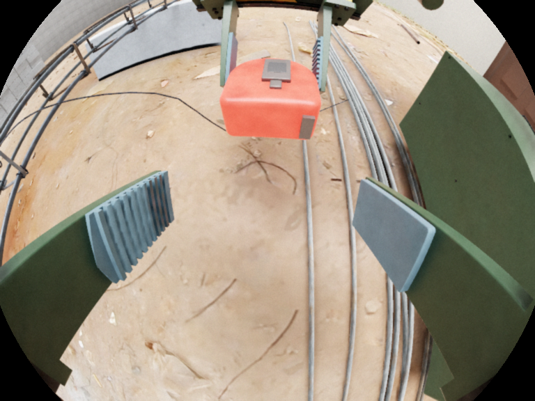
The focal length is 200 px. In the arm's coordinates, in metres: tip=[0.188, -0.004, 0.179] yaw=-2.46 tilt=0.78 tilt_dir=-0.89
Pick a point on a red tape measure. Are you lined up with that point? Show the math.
Red tape measure: pixel (254, 103)
Where the gripper would land, going straight down: (262, 257)
Gap right in the image ≈ -0.007 m
Gap up in the image ≈ 0.065 m
Image right, in the arm's axes = (cos(yaw), sin(yaw)) = (cos(-2.46), sin(-2.46)) = (-0.777, -0.630)
Image up, in the arm's axes = (-sin(yaw), cos(yaw)) = (0.630, -0.777)
Move = gap right × image right + gap up × image up = -0.007 × (-0.777, -0.630) + 0.065 × (0.630, -0.777) = (0.046, -0.046) m
New position = tip + move = (0.188, -0.004) + (0.046, -0.046) = (0.234, -0.050) m
Length of the move = √(0.046² + (-0.046)²) = 0.065 m
Lined up (within 0.02 m)? 0.065 ≥ 0.02, so no
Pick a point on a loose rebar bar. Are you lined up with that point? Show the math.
Loose rebar bar: pixel (312, 316)
Where the gripper would land, going straight down: (262, 257)
Gap right in the image ≈ 0.072 m
Gap up in the image ≈ -0.086 m
Image right, in the arm's axes = (cos(yaw), sin(yaw)) = (cos(-2.46), sin(-2.46)) = (-0.777, -0.630)
Image up, in the arm's axes = (-sin(yaw), cos(yaw)) = (0.630, -0.777)
Move = gap right × image right + gap up × image up = 0.072 × (-0.777, -0.630) + (-0.086) × (0.630, -0.777) = (-0.110, 0.021) m
New position = tip + move = (0.188, -0.004) + (-0.110, 0.021) = (0.078, 0.017) m
Length of the move = √((-0.110)² + 0.021²) = 0.112 m
Lined up (within 0.02 m)? 0.112 ≥ 0.02, so no
